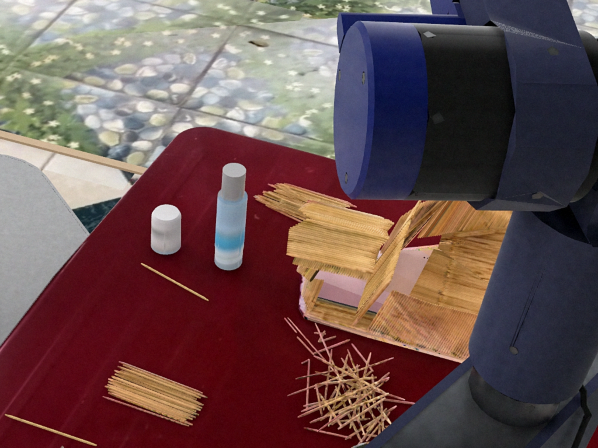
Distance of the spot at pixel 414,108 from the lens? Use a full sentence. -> The spot at pixel 414,108 is at a depth of 25.6 centimeters.
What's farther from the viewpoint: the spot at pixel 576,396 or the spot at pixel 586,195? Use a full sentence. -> Checking the spot at pixel 576,396 against the spot at pixel 586,195, the farther from the camera turns out to be the spot at pixel 576,396.
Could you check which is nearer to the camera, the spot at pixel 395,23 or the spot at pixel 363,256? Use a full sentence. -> Measured from the camera, the closer of the spot at pixel 395,23 and the spot at pixel 363,256 is the spot at pixel 395,23.
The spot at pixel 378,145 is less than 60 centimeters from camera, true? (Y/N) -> Y
